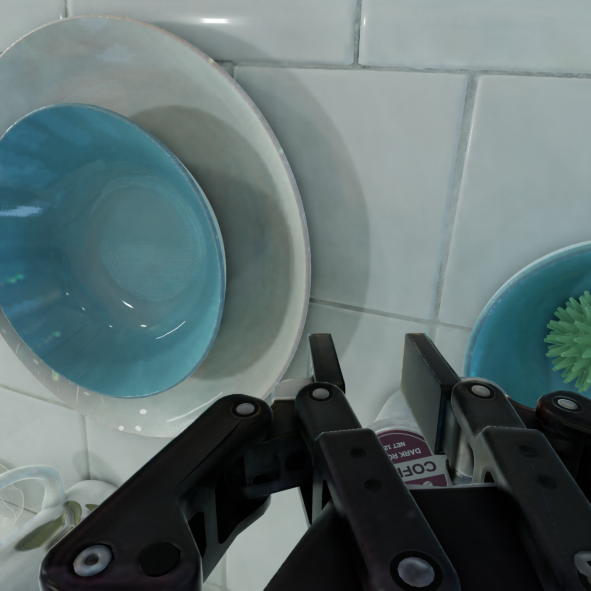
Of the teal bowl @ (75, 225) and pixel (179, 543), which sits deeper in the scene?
teal bowl @ (75, 225)
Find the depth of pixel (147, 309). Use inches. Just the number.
11.7
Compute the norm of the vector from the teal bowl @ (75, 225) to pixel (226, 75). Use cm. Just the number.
13.6
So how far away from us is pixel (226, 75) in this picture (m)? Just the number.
0.216
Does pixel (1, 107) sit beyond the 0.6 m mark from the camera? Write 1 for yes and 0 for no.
0
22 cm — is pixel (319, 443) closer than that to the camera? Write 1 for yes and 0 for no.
1
